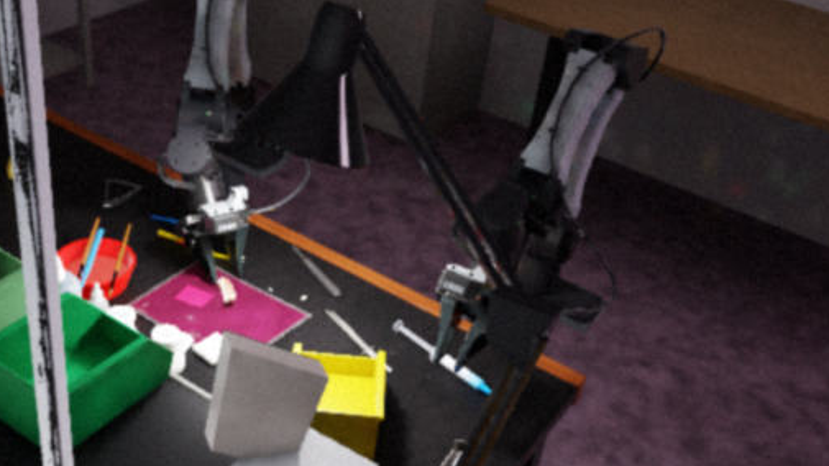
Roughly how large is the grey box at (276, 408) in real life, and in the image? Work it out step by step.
True size ≈ 9.2 cm
Edges: (213, 388), (311, 420)
Size in pixels = sqrt((311 - 213)^2 + (420 - 388)^2) = 103 px
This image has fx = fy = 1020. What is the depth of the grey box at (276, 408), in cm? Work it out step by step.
Distance = focal length * true size / size in pixels = 1020 * 9.2 / 103 = 91.1 cm
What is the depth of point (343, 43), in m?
1.189
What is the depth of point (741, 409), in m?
2.587
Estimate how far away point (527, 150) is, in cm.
135.4
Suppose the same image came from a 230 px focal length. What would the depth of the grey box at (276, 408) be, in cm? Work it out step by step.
Distance = focal length * true size / size in pixels = 230 * 9.2 / 103 = 20.5 cm
